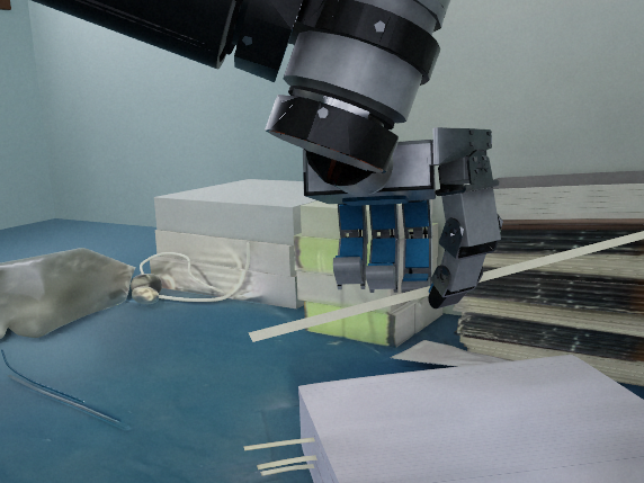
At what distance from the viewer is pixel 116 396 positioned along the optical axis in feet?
3.379

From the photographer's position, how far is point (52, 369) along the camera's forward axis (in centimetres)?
114.4

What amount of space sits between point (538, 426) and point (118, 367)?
0.751 meters

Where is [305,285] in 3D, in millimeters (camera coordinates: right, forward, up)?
(-35, 1301, -91)

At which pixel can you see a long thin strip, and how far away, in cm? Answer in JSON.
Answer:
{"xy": [405, 296], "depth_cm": 55.5}

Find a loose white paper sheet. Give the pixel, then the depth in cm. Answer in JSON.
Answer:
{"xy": [425, 355], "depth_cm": 113.7}

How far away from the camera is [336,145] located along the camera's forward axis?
303 millimetres

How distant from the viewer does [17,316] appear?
1.341 m

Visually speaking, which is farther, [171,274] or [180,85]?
[180,85]

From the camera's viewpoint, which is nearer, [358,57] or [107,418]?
[358,57]

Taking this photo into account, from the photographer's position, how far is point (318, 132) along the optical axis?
30.3 cm

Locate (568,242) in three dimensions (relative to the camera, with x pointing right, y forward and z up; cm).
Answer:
(40.0, 105.6, -0.2)

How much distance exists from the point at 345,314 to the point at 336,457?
0.230m

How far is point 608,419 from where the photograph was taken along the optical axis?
2.462ft

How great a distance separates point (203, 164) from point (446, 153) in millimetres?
1976

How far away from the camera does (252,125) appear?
7.281 feet

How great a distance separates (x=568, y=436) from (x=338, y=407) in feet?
0.868

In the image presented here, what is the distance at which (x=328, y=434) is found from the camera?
0.729 metres

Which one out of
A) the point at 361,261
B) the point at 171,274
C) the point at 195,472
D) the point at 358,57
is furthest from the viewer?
the point at 171,274
